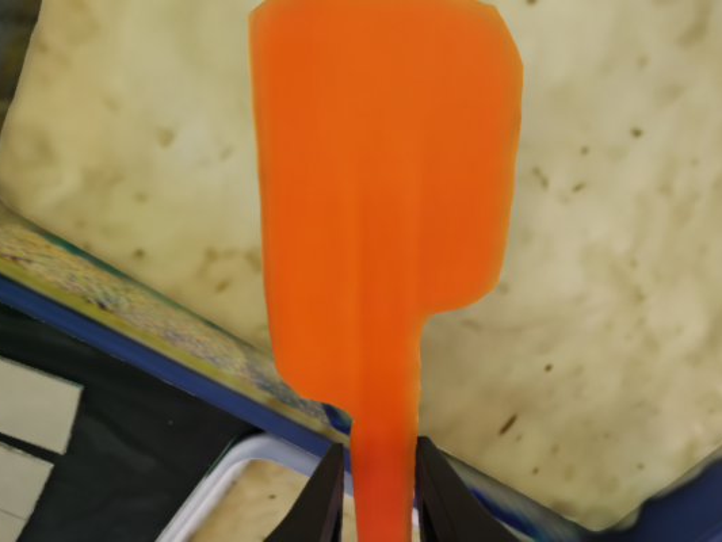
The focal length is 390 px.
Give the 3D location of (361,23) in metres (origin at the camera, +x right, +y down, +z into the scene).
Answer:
(0.000, -0.044, 0.069)

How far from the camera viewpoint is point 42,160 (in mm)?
148

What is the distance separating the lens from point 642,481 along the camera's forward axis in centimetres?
18.9

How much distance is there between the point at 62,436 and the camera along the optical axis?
22.4cm

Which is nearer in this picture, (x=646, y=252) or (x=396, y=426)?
(x=396, y=426)

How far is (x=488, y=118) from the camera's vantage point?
0.243ft

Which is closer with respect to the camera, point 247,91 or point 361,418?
point 361,418

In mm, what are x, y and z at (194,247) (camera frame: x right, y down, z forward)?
(-69, -10, 162)

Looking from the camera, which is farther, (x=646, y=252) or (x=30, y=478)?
(x=30, y=478)

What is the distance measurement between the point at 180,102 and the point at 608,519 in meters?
0.281

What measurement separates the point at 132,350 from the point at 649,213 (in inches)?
8.32

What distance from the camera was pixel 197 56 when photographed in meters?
0.144

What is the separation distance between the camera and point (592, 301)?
17.0cm

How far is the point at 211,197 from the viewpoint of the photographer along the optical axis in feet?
0.526

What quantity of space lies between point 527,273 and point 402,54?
0.122 meters

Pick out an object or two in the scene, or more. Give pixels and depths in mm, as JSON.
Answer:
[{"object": "cream dough sheet", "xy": [11, 390], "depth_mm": 214}, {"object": "orange spatula", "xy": [400, 113], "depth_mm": 74}]

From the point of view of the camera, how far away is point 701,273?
16.3cm
